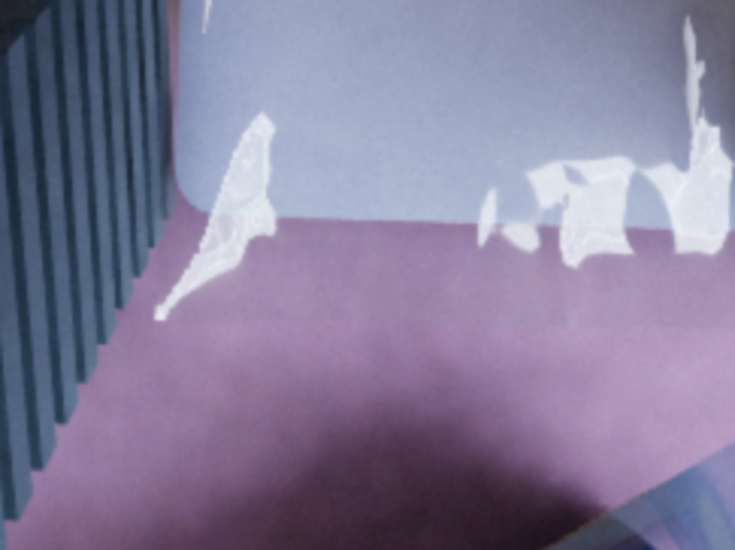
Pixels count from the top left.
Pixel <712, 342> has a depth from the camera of 0.12 meters.
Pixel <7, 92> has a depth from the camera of 0.07 meters.
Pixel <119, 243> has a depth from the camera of 0.09 meters.
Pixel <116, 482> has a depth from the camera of 0.12 meters.
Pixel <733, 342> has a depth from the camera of 0.12 meters.
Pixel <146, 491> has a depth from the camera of 0.12 meters.
